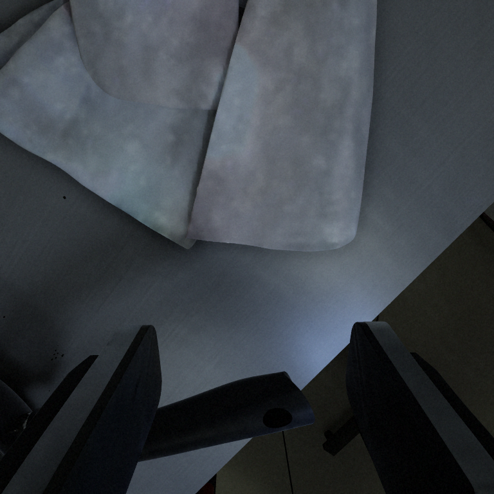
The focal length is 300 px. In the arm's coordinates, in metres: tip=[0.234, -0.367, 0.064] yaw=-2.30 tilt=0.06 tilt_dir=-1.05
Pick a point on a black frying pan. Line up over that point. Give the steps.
Black frying pan: pixel (193, 424)
Going straight down, the gripper lands at: (246, 237)
Offset right in the picture: about -0.026 m
Offset up in the picture: about -0.078 m
Picture right, in the arm's axes = (cos(yaw), sin(yaw)) = (cos(-2.30), sin(-2.30)) = (-0.666, -0.746)
Picture up, in the arm's axes = (-sin(yaw), cos(yaw)) = (0.746, -0.666)
Move = offset right * picture right + offset up * picture up = -0.026 * (-0.666, -0.746) + (-0.078) * (0.746, -0.666) = (-0.041, 0.071) m
New position = tip + move = (0.234, -0.367) + (-0.041, 0.071) = (0.193, -0.296) m
Distance to move = sqrt((-0.041)^2 + 0.071^2) = 0.082 m
Lined up before the move (within 0.02 m)? 0.082 >= 0.02, so no
